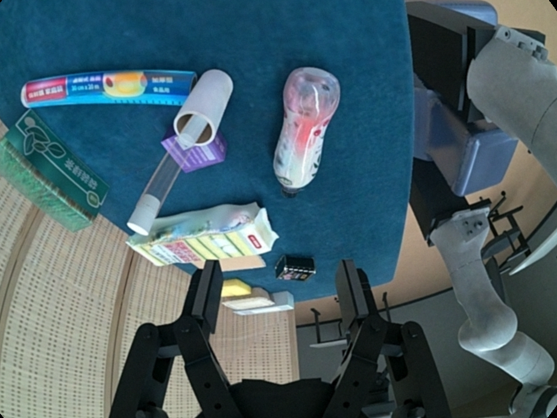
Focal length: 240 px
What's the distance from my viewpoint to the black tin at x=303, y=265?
25.7 inches
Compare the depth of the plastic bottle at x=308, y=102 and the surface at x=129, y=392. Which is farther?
the plastic bottle at x=308, y=102
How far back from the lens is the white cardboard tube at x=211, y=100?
8.8 inches
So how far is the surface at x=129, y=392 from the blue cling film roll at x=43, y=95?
15.0 inches
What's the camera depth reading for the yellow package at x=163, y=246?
18.3 inches
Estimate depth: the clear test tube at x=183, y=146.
8.2 inches
